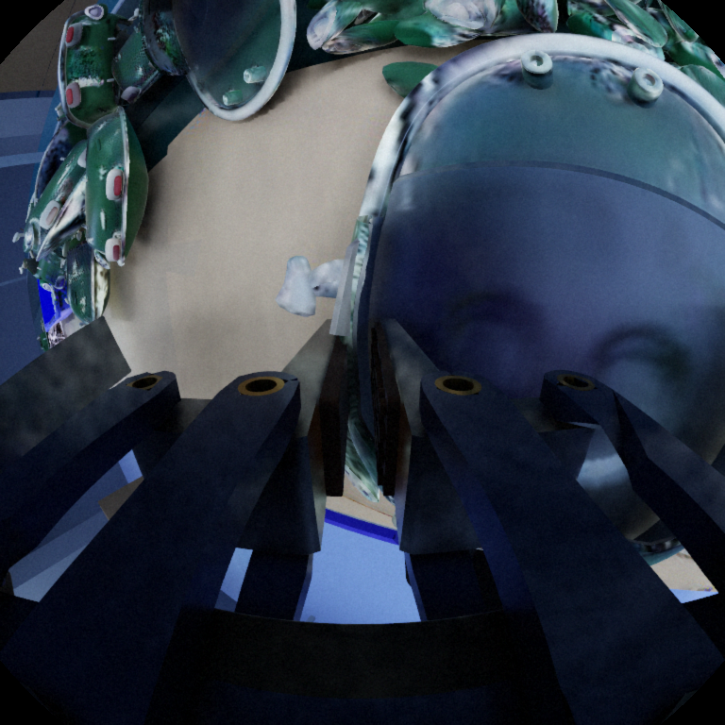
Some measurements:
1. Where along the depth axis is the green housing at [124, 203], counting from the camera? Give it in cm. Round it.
17 centimeters
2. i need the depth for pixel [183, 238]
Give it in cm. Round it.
22 centimeters
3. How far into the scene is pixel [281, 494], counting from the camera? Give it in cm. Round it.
4 centimeters
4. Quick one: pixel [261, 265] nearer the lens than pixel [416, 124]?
No
